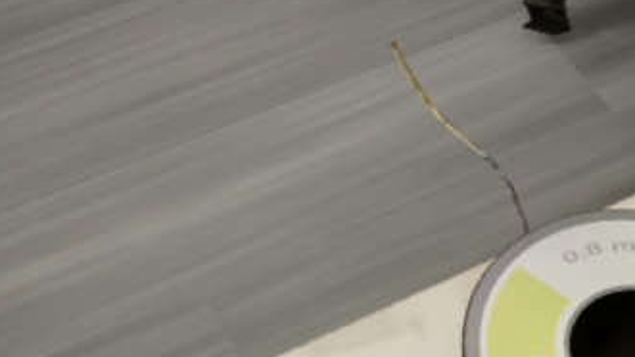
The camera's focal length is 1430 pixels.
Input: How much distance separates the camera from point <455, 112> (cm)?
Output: About 156.1 centimetres.
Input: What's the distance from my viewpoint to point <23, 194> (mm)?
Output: About 1486 millimetres.
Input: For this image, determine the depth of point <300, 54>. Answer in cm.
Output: About 161.4 centimetres.
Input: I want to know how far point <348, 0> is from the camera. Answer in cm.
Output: About 166.8 centimetres.
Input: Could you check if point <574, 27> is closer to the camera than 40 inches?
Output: No.
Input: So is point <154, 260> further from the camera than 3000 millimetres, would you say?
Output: No.
